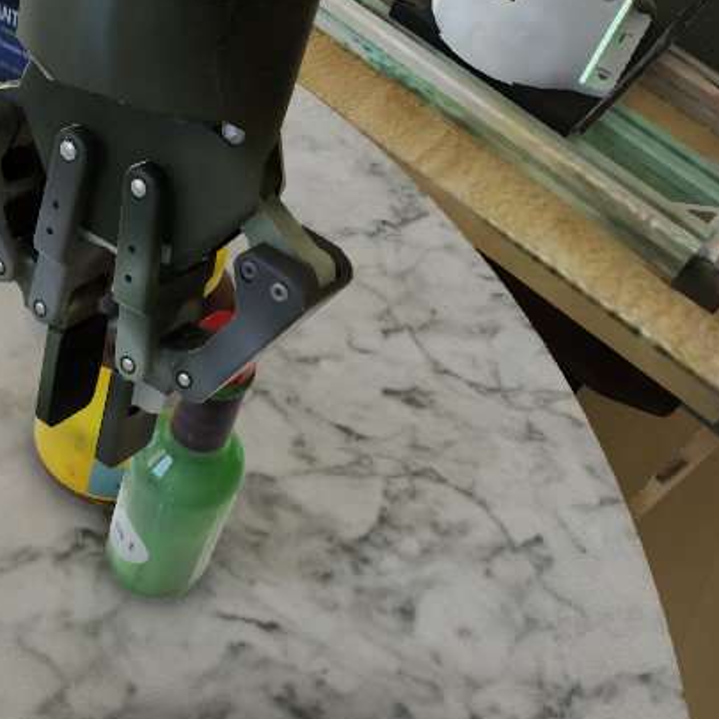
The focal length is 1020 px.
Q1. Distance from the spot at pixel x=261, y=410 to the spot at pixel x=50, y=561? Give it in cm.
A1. 14.2

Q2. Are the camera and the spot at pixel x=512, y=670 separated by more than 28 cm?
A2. yes

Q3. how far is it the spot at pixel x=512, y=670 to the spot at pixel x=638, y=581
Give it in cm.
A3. 10.0

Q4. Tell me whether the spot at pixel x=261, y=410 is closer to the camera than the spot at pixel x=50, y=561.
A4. no

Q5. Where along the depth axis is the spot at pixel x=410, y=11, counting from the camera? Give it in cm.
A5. 81.0

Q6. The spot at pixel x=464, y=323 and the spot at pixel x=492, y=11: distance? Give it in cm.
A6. 26.8

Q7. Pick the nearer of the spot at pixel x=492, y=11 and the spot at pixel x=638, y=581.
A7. spot at pixel x=638, y=581

